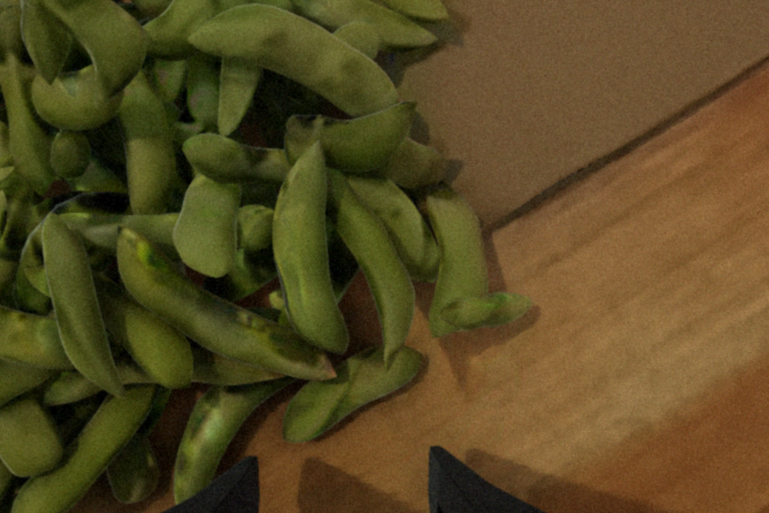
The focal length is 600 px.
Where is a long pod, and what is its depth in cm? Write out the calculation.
Position in the image: (225, 328)
Opposite edges: (117, 254), (314, 380)
Span in pixels = sqrt((314 - 117)^2 + (380 - 254)^2) = 234 px
Actual span ≈ 5.9 cm
Depth = focal length * actual span / span in pixels = 600 * 5.9 / 234 = 15.1 cm
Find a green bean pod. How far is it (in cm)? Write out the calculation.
Position in the image: (327, 408)
Opposite edges: (282, 426), (413, 349)
Span in pixels = sqrt((413 - 282)^2 + (426 - 349)^2) = 152 px
Actual span ≈ 4.2 cm
Depth = focal length * actual span / span in pixels = 600 * 4.2 / 152 = 16.6 cm
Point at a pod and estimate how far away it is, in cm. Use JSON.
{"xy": [401, 296], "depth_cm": 14.2}
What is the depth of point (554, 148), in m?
0.175
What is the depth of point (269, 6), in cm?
14.5
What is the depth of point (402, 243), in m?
0.162
